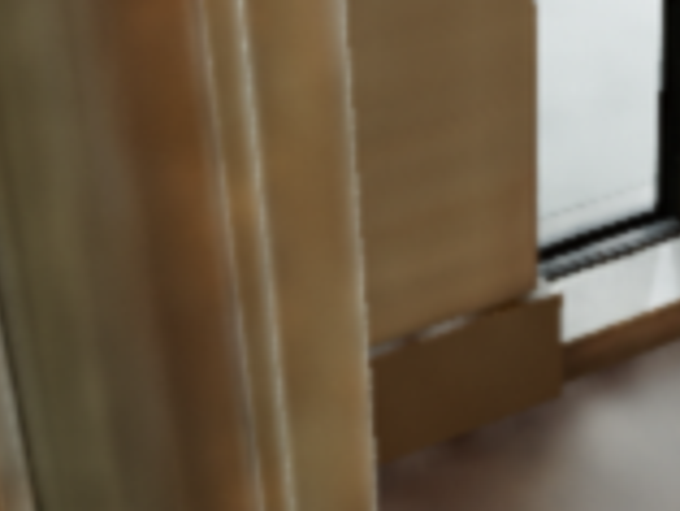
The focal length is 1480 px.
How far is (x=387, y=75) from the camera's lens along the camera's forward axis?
0.995m

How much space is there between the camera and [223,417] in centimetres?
72.1

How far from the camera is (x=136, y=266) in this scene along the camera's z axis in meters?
0.692

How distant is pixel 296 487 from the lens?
2.852 ft

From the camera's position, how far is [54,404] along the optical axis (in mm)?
846

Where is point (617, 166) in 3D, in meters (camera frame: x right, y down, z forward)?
(0.284, -0.092, 1.531)

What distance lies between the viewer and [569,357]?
3.902ft

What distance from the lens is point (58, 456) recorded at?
87.3cm

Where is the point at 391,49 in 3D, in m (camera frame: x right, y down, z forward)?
(0.034, -0.138, 0.989)

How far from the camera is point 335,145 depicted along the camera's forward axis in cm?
78.1

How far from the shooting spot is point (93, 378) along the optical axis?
770mm
